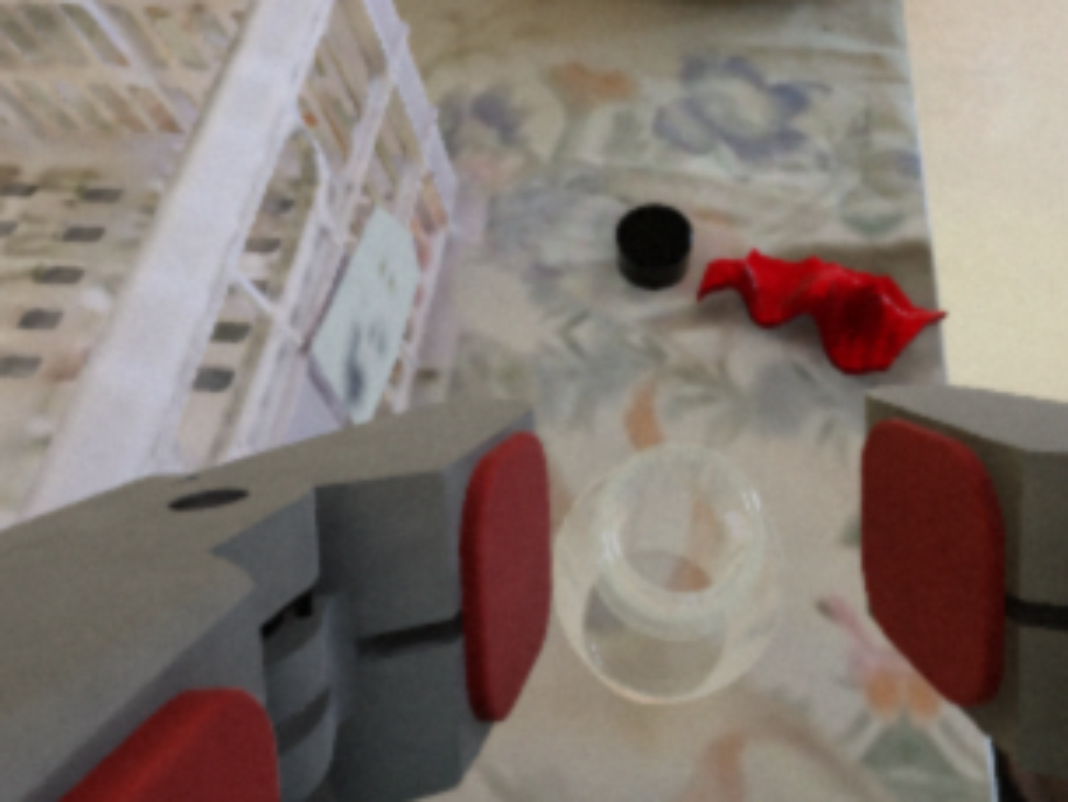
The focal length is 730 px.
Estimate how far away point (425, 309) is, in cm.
32.8
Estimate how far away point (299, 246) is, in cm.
20.6
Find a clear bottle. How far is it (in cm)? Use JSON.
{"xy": [660, 572], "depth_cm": 28.2}
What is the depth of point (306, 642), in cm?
6.1
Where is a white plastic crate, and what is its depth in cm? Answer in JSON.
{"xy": [131, 337], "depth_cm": 14.0}
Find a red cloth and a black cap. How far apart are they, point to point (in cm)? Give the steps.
Red cloth: pixel (866, 341), depth: about 31.0 cm
Black cap: pixel (646, 243), depth: about 32.7 cm
Offset across the image: about 10.3 cm
Depth offset = 32.7 - 31.0 = 1.7 cm
Total distance = sqrt(offset across the image^2 + depth offset^2) = sqrt(10.3^2 + 1.7^2) = 10.4 cm
